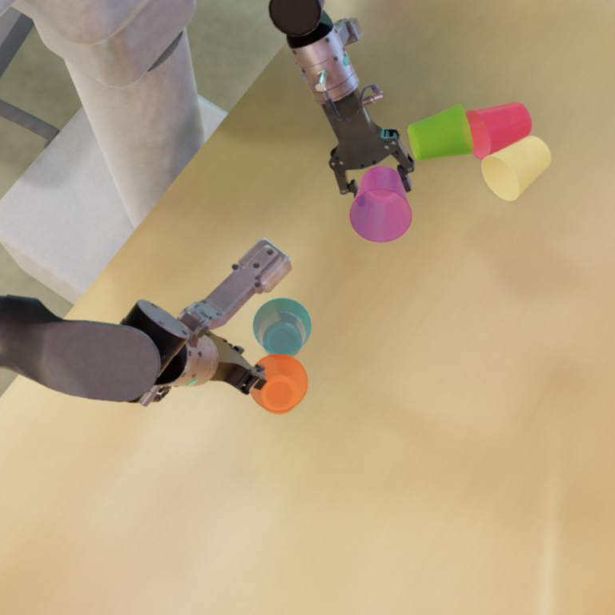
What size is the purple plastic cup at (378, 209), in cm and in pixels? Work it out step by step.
Real size ≈ 9.4 cm
Opposite edges: (366, 171), (389, 241)
Size in the image = √((389 − 366)² + (241 − 171)²) = 74 px
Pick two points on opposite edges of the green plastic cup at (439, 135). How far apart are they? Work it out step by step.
Real size ≈ 6.2 cm
Opposite edges: (434, 114), (445, 156)
Size in the image = √((445 − 434)² + (156 − 114)²) = 43 px
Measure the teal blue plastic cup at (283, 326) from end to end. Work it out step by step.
Real size ≈ 7.5 cm
Opposite edges: (253, 323), (310, 329)
Size in the image = √((310 − 253)² + (329 − 323)²) = 57 px
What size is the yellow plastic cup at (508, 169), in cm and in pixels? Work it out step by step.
Real size ≈ 10.1 cm
Opposite edges: (490, 188), (540, 138)
Size in the image = √((540 − 490)² + (188 − 138)²) = 71 px
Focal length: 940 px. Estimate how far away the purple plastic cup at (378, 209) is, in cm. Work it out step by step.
Depth = focal length × real size / size in the image = 940 × 9.4 / 74 = 119.4 cm
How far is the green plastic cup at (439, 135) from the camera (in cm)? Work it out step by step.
Depth = focal length × real size / size in the image = 940 × 6.2 / 43 = 135.5 cm
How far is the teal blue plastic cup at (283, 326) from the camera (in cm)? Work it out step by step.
Depth = focal length × real size / size in the image = 940 × 7.5 / 57 = 123.7 cm
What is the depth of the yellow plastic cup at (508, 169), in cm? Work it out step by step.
Depth = focal length × real size / size in the image = 940 × 10.1 / 71 = 133.7 cm
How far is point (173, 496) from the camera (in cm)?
120.8
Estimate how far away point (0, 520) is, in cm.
118.3
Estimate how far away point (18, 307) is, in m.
0.82
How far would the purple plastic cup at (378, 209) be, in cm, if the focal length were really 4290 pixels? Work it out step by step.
Depth = focal length × real size / size in the image = 4290 × 9.4 / 74 = 544.9 cm
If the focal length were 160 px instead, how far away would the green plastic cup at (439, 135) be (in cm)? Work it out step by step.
Depth = focal length × real size / size in the image = 160 × 6.2 / 43 = 23.1 cm
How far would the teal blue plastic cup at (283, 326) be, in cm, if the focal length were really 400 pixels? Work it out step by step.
Depth = focal length × real size / size in the image = 400 × 7.5 / 57 = 52.6 cm
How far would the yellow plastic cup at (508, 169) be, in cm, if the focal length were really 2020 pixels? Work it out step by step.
Depth = focal length × real size / size in the image = 2020 × 10.1 / 71 = 287.4 cm
